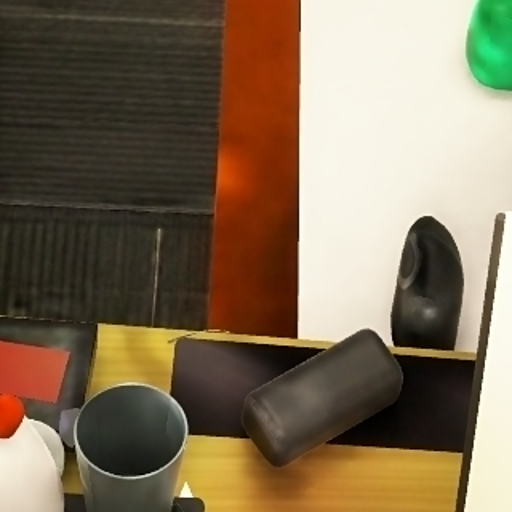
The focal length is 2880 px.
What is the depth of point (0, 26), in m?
3.576
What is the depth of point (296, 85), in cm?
355.3
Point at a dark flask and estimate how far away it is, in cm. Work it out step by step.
Position in the image: (301, 420)
Edge pixels: (251, 438), (393, 356)
Size in pixels = √((393 - 251)² + (438 - 356)²) = 164 px
Actual size ≈ 13.4 cm
Distance = focal length · actual size / size in pixels = 2880 · 13.4 / 164 = 235.3 cm
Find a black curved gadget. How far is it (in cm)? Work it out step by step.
Position in the image: (421, 293)
Edge pixels: (396, 278), (463, 289)
Size in pixels = √((463 - 396)² + (289 - 278)²) = 68 px
Actual size ≈ 6.1 cm
Distance = focal length · actual size / size in pixels = 2880 · 6.1 / 68 = 258.4 cm
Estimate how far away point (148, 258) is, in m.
3.394
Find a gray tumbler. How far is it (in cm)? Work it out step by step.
Position in the image: (146, 444)
Edge pixels: (75, 447), (185, 447)
Size in pixels = 185 - 75 = 110 px
Actual size ≈ 8.4 cm
Distance = focal length · actual size / size in pixels = 2880 · 8.4 / 110 = 219.9 cm
